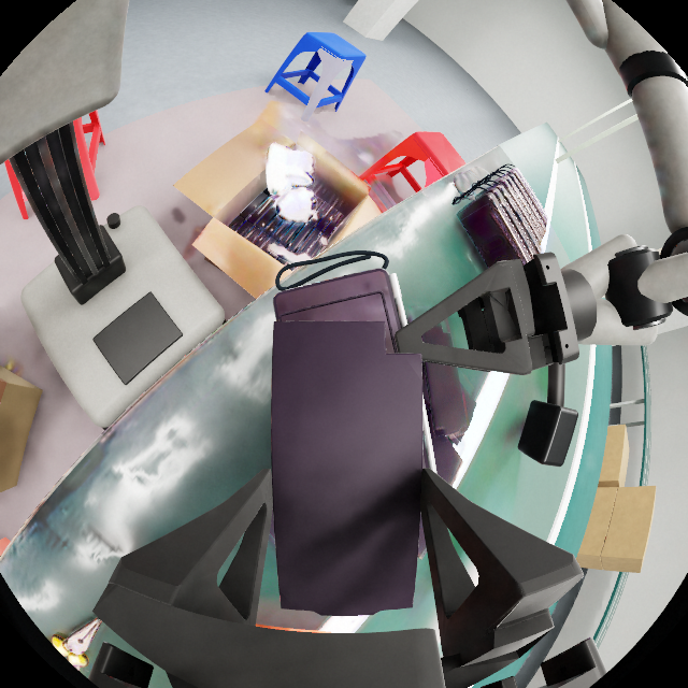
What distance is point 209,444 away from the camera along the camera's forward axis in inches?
8.70

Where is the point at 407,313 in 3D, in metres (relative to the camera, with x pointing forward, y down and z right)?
(0.360, -0.037, 0.078)

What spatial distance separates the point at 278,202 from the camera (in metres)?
0.92

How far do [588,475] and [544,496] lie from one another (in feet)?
1.20

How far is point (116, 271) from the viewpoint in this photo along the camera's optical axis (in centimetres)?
58.4

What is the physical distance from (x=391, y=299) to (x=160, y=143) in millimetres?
1351

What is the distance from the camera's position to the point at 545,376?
548 mm

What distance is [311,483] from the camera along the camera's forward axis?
11.5 centimetres

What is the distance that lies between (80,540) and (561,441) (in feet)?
1.24

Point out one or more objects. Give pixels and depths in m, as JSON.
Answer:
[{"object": "red stool", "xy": [436, 152], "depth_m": 1.042}, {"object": "blue stool", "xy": [334, 47], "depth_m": 0.947}, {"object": "crumpled white scrap", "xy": [284, 159], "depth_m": 0.857}]

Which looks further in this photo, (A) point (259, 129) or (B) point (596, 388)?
(A) point (259, 129)

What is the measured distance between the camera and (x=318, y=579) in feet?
0.35

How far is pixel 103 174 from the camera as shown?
0.76 meters

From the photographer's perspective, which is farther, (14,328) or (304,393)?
(14,328)

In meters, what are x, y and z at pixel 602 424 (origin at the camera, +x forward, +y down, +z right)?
(0.772, 0.289, 0.932)

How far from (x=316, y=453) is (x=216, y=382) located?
15.3cm

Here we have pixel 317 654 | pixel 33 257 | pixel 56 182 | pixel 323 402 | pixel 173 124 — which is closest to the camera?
pixel 317 654

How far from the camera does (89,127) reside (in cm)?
63.4
